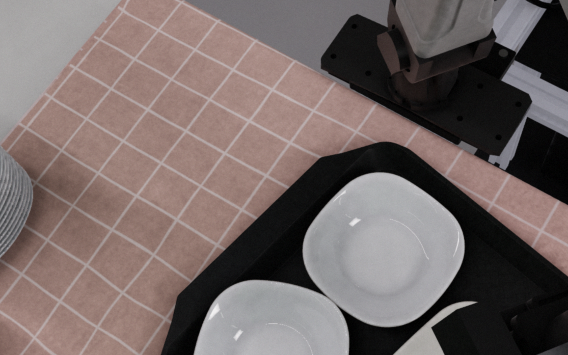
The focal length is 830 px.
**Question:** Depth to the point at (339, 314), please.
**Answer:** 68.2 centimeters

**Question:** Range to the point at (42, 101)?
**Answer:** 84.2 centimeters

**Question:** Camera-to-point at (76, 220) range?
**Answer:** 78.4 centimeters

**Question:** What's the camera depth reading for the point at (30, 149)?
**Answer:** 82.1 centimeters

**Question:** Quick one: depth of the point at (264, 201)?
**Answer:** 77.0 centimeters

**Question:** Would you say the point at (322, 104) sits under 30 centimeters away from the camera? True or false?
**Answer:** False

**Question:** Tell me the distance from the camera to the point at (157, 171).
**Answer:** 79.5 centimeters

